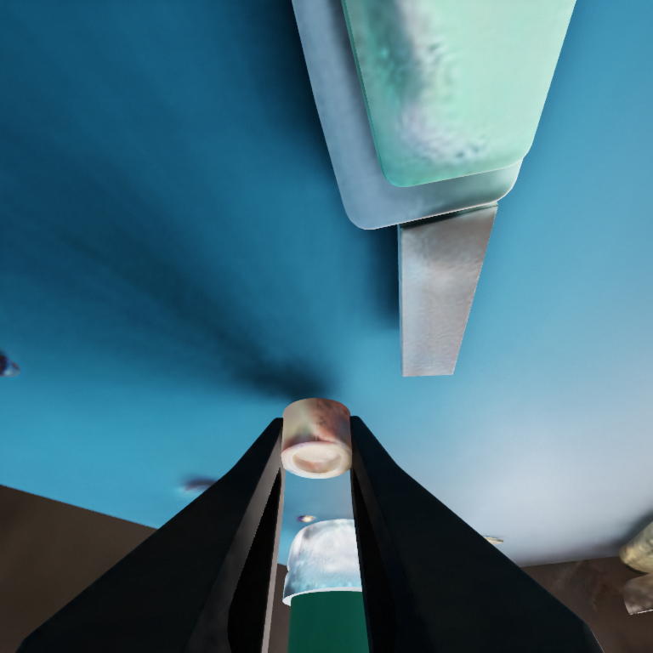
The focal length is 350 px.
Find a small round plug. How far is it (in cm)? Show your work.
Position in the image: (307, 455)
Edge pixels: (282, 438), (351, 438)
Size in pixels = 351 - 282 = 69 px
Real size ≈ 2.0 cm
Distance from the camera = focal length × real size / size in pixels = 350 × 2.0 / 69 = 10.1 cm
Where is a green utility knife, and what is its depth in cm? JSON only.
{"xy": [423, 110], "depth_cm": 4.1}
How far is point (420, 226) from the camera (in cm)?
6.1
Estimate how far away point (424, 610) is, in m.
0.042
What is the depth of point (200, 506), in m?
0.064
